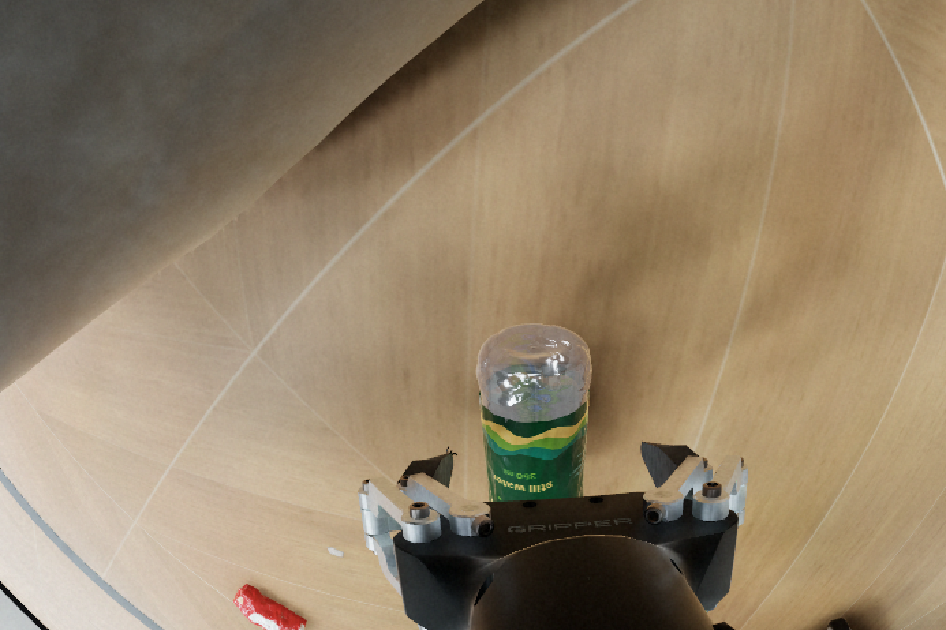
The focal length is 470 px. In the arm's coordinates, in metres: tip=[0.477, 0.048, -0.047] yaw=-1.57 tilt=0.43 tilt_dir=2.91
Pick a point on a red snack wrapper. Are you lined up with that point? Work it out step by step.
Red snack wrapper: at (257, 615)
Spot straight below the gripper: (547, 408)
Error right in the image ≈ -0.321 m
Error up in the image ≈ -0.292 m
Image right, in the arm's axes = (cos(yaw), sin(yaw)) = (cos(-1.57), sin(-1.57)) = (0.001, -1.000)
Image up, in the arm's axes = (-sin(yaw), cos(yaw)) = (1.000, 0.001)
Move = error right × image right + error up × image up = -0.321 × (0.001, -1.000) + (-0.292) × (1.000, 0.001) = (-0.292, 0.321) m
Target = tip + move = (0.477, 0.048) + (-0.292, 0.321) = (0.185, 0.369) m
Distance to move = √((-0.292)² + 0.321²) = 0.434 m
Lined up (within 0.02 m)? 0.434 ≥ 0.02, so no
